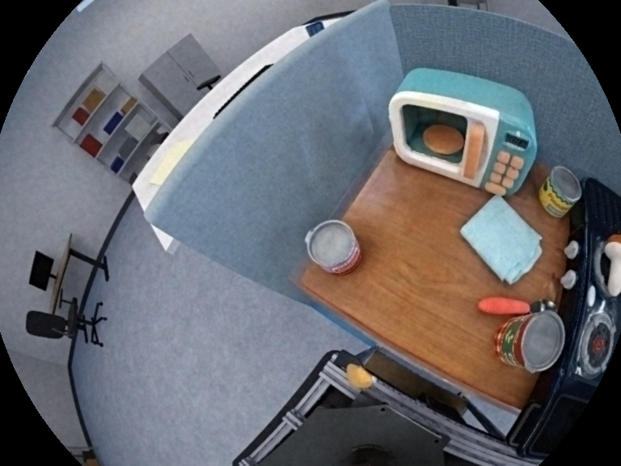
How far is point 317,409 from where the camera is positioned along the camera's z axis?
208mm

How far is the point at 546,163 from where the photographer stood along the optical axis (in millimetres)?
244

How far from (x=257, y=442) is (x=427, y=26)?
76.2 centimetres

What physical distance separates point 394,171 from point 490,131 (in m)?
0.192

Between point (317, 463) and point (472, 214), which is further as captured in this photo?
point (472, 214)

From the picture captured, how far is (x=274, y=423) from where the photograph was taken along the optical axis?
0.946 ft

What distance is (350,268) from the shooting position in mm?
312

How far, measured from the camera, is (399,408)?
0.211m

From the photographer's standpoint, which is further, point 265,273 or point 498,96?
point 265,273

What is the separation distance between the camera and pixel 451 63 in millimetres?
244

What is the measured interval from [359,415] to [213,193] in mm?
332

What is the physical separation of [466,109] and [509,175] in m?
0.116

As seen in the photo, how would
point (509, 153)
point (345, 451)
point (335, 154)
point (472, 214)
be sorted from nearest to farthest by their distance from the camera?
point (345, 451), point (509, 153), point (472, 214), point (335, 154)

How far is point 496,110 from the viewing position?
0.572 ft

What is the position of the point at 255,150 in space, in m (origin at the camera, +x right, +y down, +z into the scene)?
(-0.081, -0.121, 0.305)

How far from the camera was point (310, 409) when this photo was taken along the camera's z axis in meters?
0.278

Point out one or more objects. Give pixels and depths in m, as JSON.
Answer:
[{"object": "red-handled spoon", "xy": [500, 302], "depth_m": 0.208}, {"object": "folded light blue cloth", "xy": [499, 246], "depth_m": 0.241}, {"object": "teal toy microwave", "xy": [456, 137], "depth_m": 0.253}]

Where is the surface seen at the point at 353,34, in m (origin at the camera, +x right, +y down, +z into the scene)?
(0.092, -0.420, 0.338)
